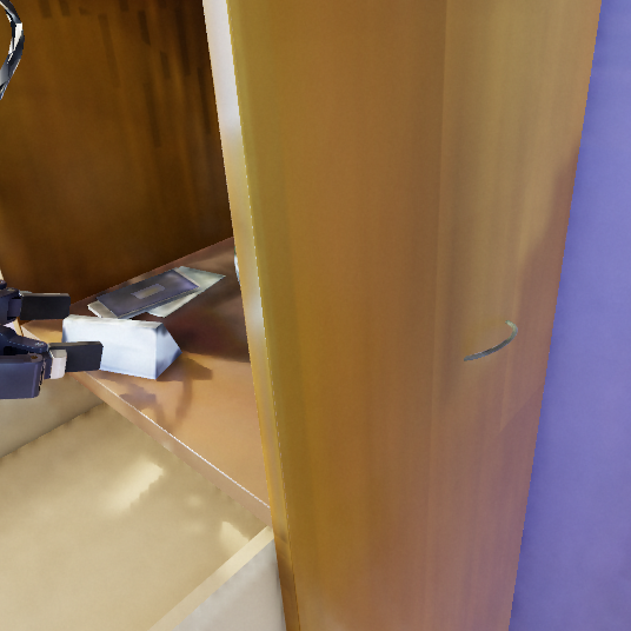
The distance between the lens and the cards seen at <166, 287> is 592 mm.
The distance from the camera to pixel <90, 374> minus the distance to pixel <190, 451> comes out to 80 mm.
The white block seen at <160, 350> and pixel <75, 238> differ in depth, and the closer of them is the white block seen at <160, 350>.
The segment joining the cards seen at <166, 287> and pixel <236, 26> has a length of 402 mm.
From where the picture was taken, pixel <236, 26> is about 215 mm away.
Seen from the camera, pixel <410, 512> lies at a depth of 474 mm.
